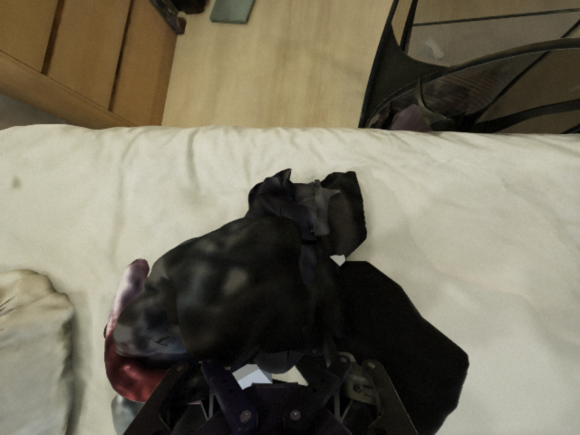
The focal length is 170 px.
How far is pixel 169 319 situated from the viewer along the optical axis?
172 millimetres

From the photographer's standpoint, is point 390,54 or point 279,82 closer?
point 390,54

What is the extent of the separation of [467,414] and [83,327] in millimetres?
704

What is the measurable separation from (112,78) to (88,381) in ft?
4.618

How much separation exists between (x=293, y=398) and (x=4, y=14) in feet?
4.930

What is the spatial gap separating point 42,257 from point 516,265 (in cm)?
94.4

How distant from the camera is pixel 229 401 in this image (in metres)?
0.095

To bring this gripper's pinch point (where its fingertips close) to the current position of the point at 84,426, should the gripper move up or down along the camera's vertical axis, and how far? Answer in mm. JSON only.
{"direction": "down", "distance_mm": 312}

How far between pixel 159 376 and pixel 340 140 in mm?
433

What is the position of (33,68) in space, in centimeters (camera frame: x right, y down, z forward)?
(-108.1, -62.7, 73.4)

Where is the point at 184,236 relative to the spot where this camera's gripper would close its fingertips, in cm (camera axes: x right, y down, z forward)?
(-20.2, -8.6, 16.4)

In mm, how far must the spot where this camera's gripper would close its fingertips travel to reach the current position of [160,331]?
151

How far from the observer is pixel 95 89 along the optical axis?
921mm

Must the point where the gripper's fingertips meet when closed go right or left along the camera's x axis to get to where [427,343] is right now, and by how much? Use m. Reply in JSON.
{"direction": "right", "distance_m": 0.132}

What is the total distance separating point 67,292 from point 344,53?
1503 millimetres

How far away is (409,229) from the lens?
0.256 meters

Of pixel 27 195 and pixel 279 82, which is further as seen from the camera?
pixel 279 82

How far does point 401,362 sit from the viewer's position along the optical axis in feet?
0.515

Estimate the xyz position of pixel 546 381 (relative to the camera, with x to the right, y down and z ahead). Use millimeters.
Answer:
(304, 195, 207)

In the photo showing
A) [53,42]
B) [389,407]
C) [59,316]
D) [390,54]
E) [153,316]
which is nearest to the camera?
[389,407]

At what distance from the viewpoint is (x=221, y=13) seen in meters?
1.201

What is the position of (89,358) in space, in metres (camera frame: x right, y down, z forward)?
(-0.434, 0.305, 0.378)

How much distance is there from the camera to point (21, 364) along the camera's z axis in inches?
12.41

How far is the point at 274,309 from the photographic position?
152mm

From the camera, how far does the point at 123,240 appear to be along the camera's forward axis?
389 mm

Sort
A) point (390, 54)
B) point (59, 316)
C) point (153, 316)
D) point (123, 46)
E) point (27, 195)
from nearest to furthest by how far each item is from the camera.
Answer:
point (153, 316), point (390, 54), point (59, 316), point (27, 195), point (123, 46)

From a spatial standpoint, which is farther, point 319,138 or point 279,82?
point 279,82
